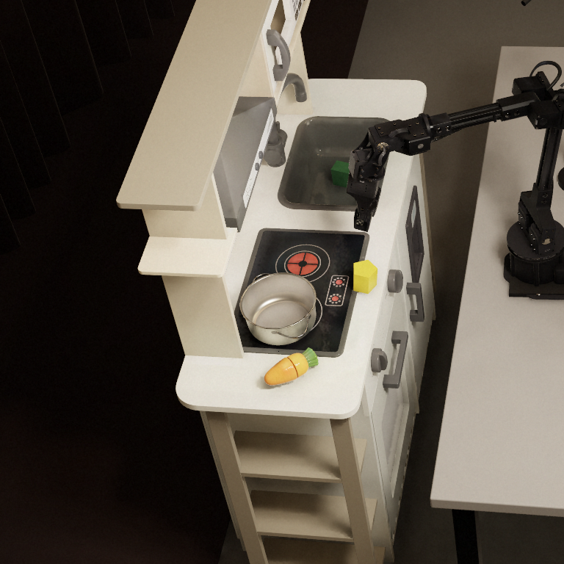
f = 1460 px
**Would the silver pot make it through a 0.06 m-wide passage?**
nope

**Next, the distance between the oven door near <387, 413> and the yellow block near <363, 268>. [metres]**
0.34 m

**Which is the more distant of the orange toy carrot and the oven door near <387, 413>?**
the oven door

